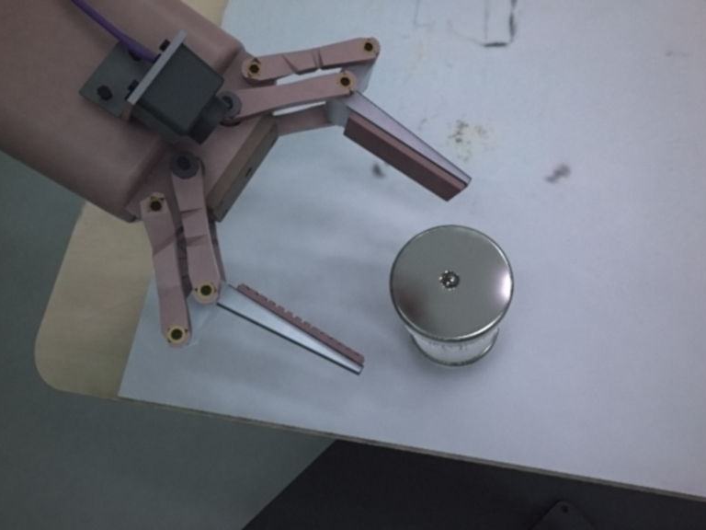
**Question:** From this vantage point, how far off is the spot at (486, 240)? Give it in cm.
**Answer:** Depth: 16.5 centimeters.

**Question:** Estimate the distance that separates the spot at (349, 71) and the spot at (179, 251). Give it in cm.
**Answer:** ~10.3 centimeters

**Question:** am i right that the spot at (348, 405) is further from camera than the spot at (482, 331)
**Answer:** yes

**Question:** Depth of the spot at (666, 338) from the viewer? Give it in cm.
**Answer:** Maybe 21.3 centimeters.

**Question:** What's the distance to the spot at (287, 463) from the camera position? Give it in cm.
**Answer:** Roughly 86.8 centimeters from the viewpoint.

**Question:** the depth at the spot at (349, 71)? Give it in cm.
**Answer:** Roughly 19.6 centimeters from the viewpoint.

